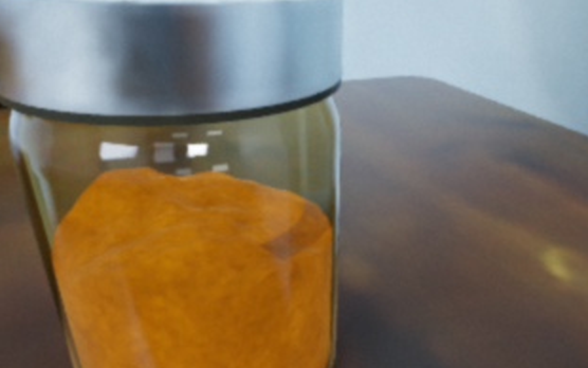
(1) Range to the silver lid jar @ <236, 258>?
Solution: The camera is 0.120 meters from the silver lid jar @ <236, 258>.
(2) Estimate the real-world distance between the spot at <148, 109> and the silver lid jar @ <236, 258>.
Solution: About 0.037 meters apart.
(3) How far does the camera sit from the spot at <219, 54>?
Solution: 0.103 meters, roughly.
(4) If I'm looking through this camera, how far away is the spot at <23, 78>?
Solution: Roughly 0.108 meters.
